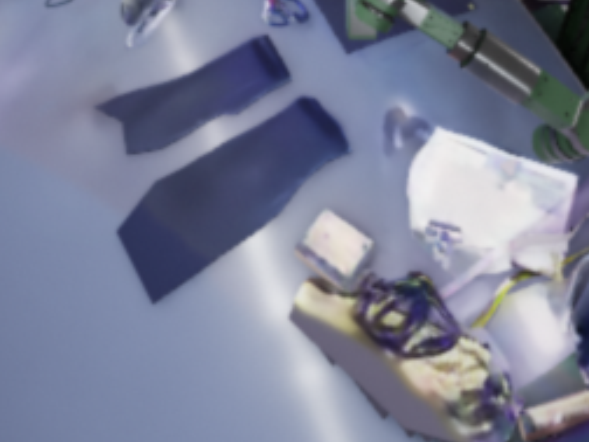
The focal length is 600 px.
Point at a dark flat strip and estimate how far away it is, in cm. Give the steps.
Pixel: (139, 108)
Edge pixels: (124, 129), (282, 60)
Size in the image = sqrt((282 - 124)**2 + (129 - 60)**2) = 172 px
True size ~ 35.4 cm
Distance = focal length * true size / size in the image = 600 * 35.4 / 172 = 123.5 cm
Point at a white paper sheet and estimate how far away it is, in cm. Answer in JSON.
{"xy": [466, 228], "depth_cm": 99.2}
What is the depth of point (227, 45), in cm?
124.2
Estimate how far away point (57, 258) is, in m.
1.156
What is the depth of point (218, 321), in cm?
104.1
